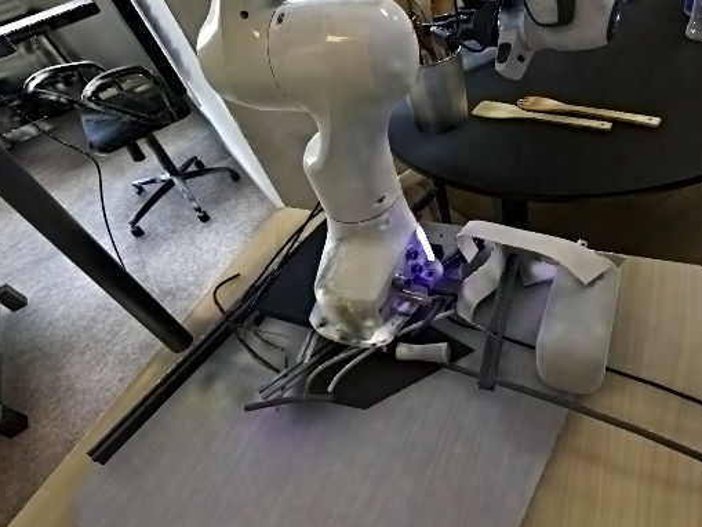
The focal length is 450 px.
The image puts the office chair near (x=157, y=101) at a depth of 218.6 cm.
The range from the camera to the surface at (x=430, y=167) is 89.2 cm.
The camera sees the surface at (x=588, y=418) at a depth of 50.0 cm.
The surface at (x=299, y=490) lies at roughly 57.0 cm from the camera.
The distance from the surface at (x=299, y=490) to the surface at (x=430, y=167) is 61.4 cm.
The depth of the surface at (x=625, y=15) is 106.3 cm.
